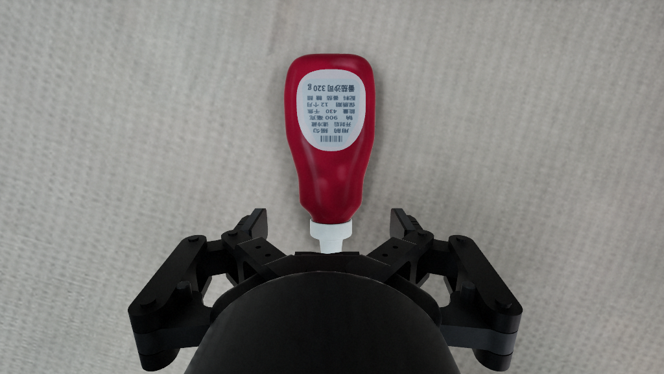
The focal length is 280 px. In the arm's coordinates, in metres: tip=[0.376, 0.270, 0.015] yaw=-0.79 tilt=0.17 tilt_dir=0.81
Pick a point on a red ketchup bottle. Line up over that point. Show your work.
Red ketchup bottle: pixel (342, 136)
Spot straight below the gripper: (329, 206)
Error right in the picture ≈ 0.010 m
Error up in the picture ≈ 0.059 m
Picture right, in the arm's axes = (cos(yaw), sin(yaw)) = (cos(-0.79), sin(-0.79)) = (0.704, -0.710)
Picture up, in the arm's axes = (-sin(yaw), cos(yaw)) = (0.710, 0.704)
Move = error right × picture right + error up × picture up = 0.010 × (0.704, -0.710) + 0.059 × (0.710, 0.704) = (0.049, 0.034) m
Target = tip + move = (0.376, 0.270) + (0.049, 0.034) = (0.425, 0.304) m
Distance to move = √(0.049² + 0.034²) = 0.060 m
Already lined up (within 0.02 m)? 0.060 ≥ 0.02, so no
